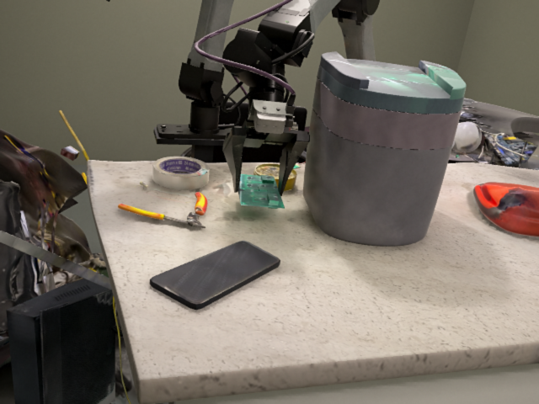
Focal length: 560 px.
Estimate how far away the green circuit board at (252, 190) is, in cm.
95.2
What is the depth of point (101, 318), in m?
1.609
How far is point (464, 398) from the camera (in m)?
0.752
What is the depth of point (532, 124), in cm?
179.2
